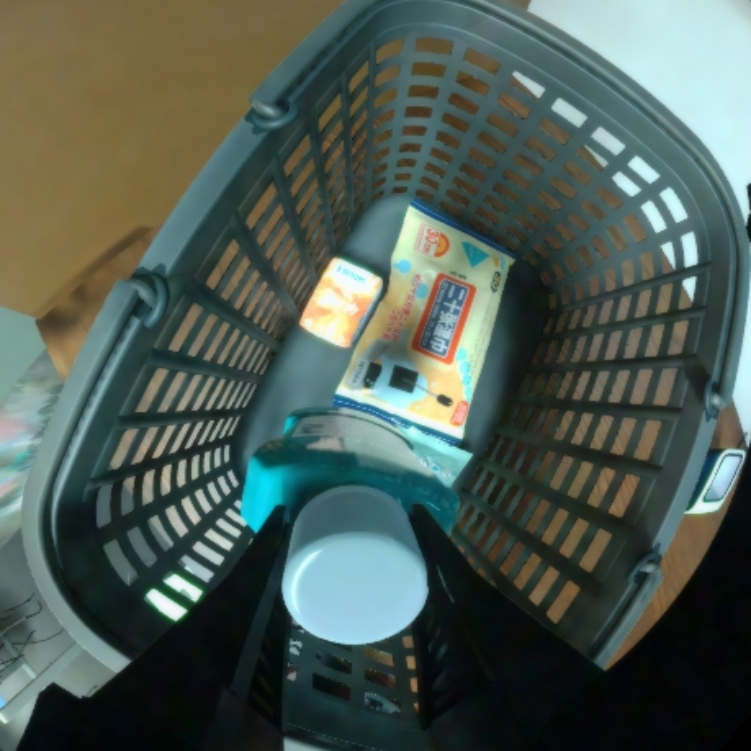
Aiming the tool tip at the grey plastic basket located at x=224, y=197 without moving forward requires 52 mm to the left and 82 mm up.
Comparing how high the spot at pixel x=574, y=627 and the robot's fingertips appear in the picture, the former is lower.
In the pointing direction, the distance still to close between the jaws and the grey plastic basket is 92 mm.
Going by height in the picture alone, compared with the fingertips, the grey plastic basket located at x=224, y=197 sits higher.
